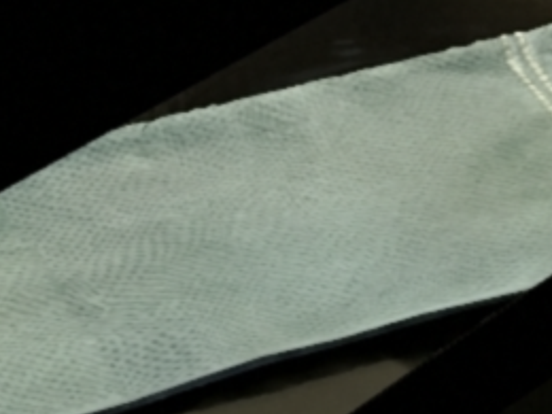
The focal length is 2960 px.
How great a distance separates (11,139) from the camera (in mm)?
663

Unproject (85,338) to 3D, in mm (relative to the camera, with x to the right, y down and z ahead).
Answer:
(-93, 64, 1447)

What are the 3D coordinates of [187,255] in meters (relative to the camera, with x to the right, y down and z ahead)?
(-0.044, 0.025, 1.495)

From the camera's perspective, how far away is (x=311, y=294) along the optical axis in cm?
146.7

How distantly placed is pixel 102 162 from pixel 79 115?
880mm

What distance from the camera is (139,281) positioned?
1.480m

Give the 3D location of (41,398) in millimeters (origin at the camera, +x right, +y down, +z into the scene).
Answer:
(-112, 91, 1411)

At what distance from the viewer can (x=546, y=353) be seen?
1.017 m

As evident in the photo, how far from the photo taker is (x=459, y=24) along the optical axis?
1655mm

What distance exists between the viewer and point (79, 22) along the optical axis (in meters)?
0.661

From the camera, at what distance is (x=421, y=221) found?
4.952 ft

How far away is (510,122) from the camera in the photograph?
157.4 centimetres

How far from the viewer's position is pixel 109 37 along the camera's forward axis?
2.198 ft
